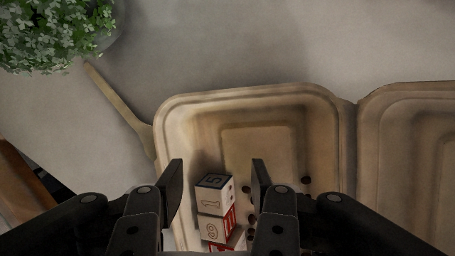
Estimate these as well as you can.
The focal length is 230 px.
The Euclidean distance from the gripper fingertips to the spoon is 14.9 centimeters.
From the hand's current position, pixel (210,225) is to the left.
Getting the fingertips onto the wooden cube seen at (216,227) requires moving 0.5 centimeters left, 8.9 centimeters down and 6.8 centimeters forward.
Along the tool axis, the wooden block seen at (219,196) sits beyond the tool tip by 6.4 centimeters.
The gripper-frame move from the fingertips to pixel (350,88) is 11.1 centimeters right, 4.6 centimeters up and 6.9 centimeters forward.
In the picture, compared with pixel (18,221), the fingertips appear higher.
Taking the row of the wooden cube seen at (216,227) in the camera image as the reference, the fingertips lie above it.
